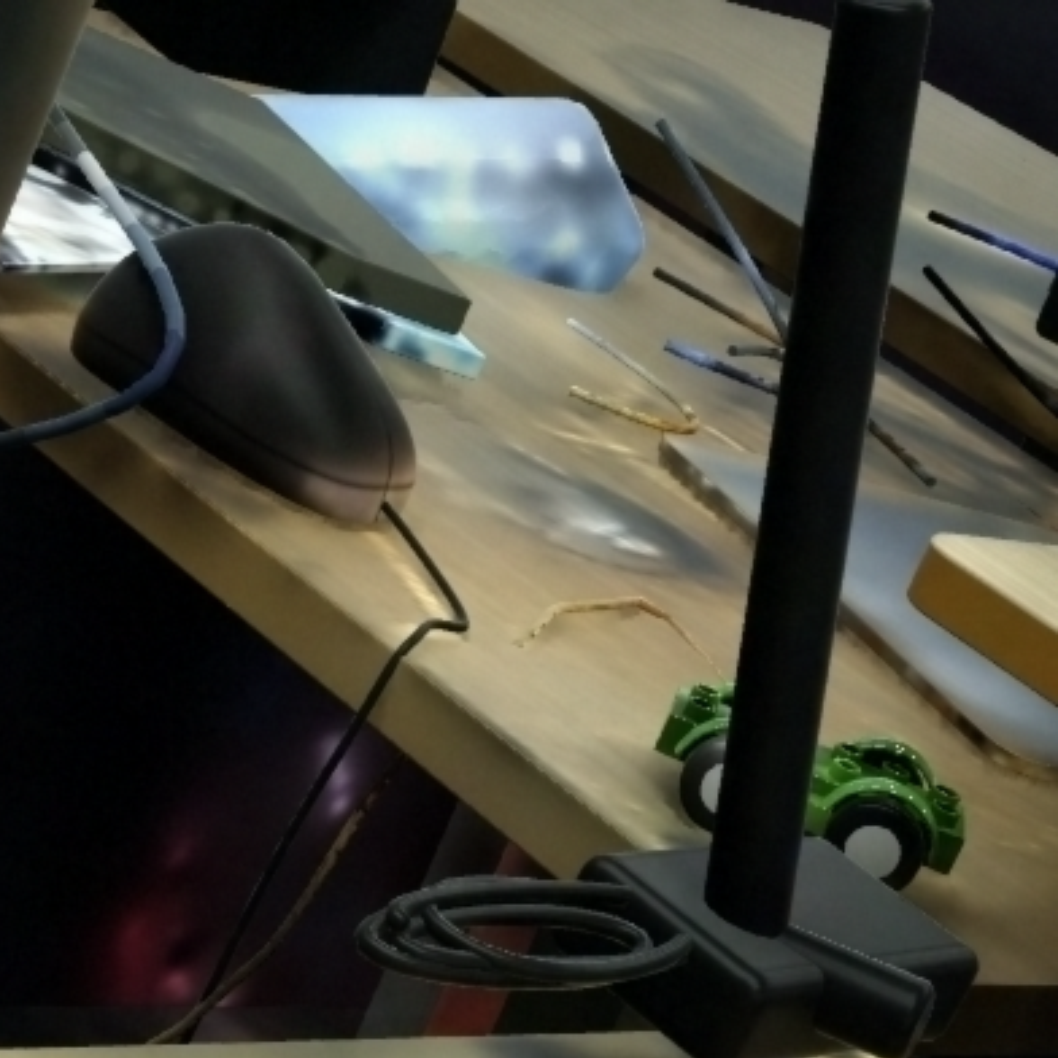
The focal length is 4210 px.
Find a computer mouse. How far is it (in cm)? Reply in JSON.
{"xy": [265, 365], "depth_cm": 136.9}
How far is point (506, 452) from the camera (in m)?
1.53
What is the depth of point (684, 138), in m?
2.07
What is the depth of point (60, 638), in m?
2.56
